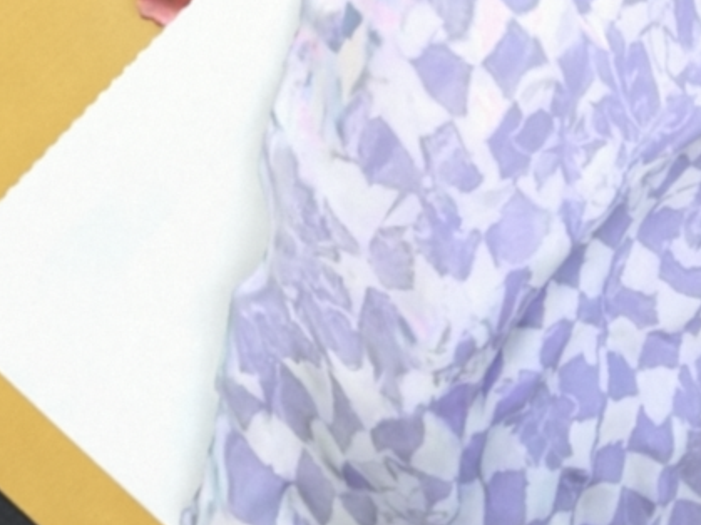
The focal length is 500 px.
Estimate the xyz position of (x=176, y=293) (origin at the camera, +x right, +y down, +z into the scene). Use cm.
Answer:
(-5.2, 0.8, 18.2)

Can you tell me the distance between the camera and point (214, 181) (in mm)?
173

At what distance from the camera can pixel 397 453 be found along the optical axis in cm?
11.7

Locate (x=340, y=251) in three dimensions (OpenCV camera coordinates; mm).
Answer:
(1, -4, 129)

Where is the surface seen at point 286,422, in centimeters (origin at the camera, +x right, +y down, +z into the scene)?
(-1.3, 4.2, 14.7)

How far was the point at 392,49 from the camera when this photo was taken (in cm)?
11.5

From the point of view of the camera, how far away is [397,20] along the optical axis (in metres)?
0.115

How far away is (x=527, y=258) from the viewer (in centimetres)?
10.9

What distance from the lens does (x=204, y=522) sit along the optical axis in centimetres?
16.2

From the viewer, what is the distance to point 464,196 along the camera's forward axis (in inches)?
4.34

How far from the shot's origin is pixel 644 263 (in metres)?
0.147

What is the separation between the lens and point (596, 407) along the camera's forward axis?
0.140 meters
